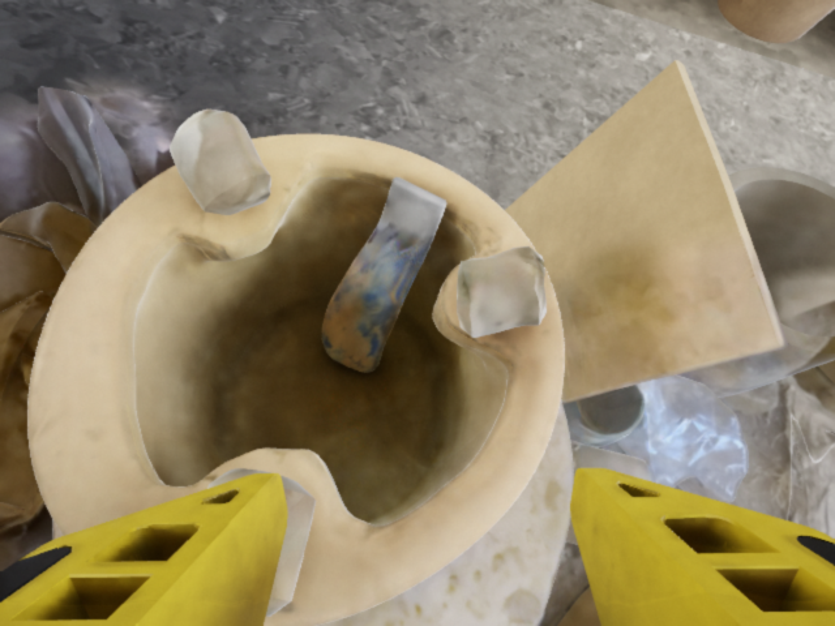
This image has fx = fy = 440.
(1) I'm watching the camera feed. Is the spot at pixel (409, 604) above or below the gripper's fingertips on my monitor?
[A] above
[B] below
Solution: [B]
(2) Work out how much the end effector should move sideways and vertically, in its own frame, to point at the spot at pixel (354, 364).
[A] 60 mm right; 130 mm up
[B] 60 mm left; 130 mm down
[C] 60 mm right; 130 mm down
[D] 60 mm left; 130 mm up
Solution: [B]
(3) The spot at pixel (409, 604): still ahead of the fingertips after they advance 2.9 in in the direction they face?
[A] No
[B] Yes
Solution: [B]
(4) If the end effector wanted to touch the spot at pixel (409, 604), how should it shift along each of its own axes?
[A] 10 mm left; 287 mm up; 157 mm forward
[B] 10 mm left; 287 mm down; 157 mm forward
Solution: [B]
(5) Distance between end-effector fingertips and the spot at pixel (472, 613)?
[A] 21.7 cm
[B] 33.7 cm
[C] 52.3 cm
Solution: [B]
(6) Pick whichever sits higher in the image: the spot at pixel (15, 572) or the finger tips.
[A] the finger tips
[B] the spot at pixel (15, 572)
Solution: [A]
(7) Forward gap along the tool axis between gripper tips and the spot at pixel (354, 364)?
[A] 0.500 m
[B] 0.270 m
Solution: [B]
